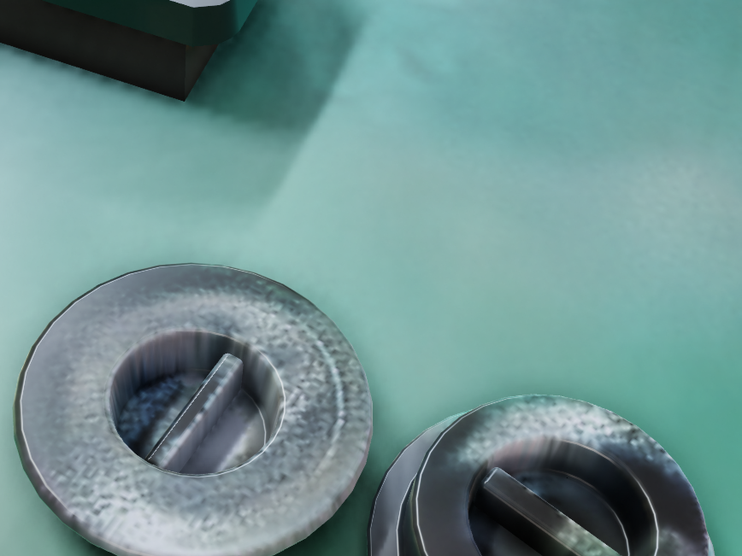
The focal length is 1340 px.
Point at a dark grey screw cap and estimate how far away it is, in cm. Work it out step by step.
Position in the image: (197, 466)
Edge pixels: (13, 416), (372, 416)
Span in pixels = 372 − 13 = 359 px
Real span ≈ 5.8 cm
Distance = focal length × real span ÷ span in pixels = 1340 × 5.8 ÷ 359 = 21.6 cm
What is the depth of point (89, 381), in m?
0.219
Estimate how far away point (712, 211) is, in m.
0.277
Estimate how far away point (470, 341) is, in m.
0.252
